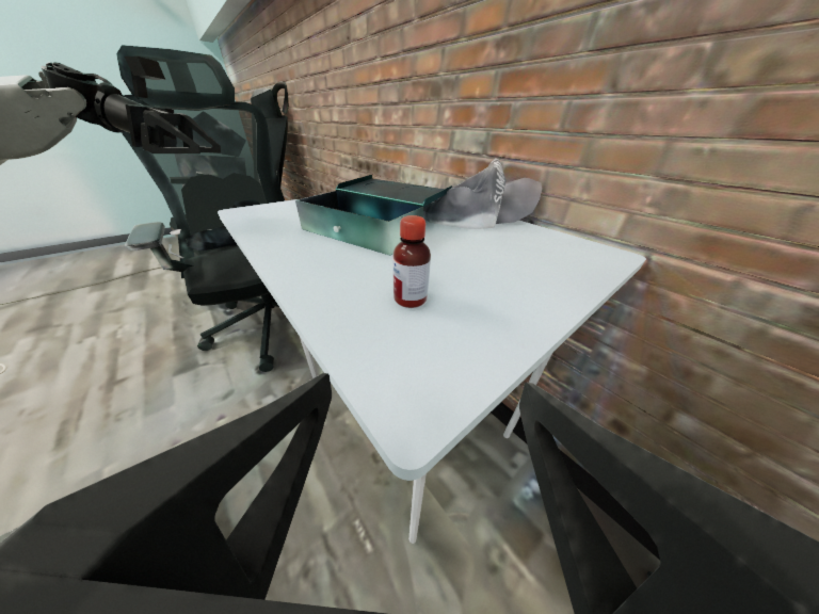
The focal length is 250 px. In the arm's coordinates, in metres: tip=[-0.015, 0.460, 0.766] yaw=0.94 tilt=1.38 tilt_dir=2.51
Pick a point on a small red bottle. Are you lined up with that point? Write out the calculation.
Small red bottle: pixel (408, 286)
Spot straight below the gripper: (404, 602)
Gap right in the image ≈ -0.018 m
Gap up in the image ≈ 0.195 m
Image right, in the arm's axes = (cos(yaw), sin(yaw)) = (cos(0.94), sin(0.94)) = (0.590, 0.808)
Image up, in the arm's axes = (-sin(yaw), cos(yaw)) = (-0.808, 0.590)
Move = gap right · image right + gap up · image up = -0.018 · (0.590, 0.808) + 0.195 · (-0.808, 0.590) = (-0.168, 0.101) m
New position = tip + move = (-0.015, 0.460) + (-0.168, 0.101) = (-0.183, 0.561) m
Distance to move = √((-0.168)² + 0.101²) = 0.196 m
Lined up (within 0.02 m)? 0.196 ≥ 0.02, so no
